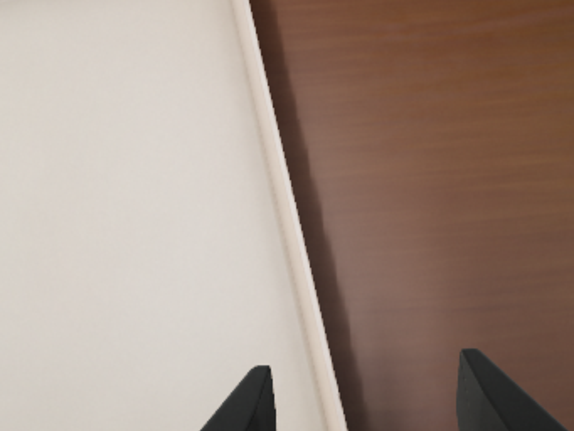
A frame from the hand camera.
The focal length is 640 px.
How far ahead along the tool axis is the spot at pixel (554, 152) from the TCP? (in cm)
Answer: 14.9
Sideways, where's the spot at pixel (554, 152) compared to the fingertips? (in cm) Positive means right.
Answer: +8.0
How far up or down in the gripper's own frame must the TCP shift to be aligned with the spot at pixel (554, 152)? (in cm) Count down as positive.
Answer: +2.1
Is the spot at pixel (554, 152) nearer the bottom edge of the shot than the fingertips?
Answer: no
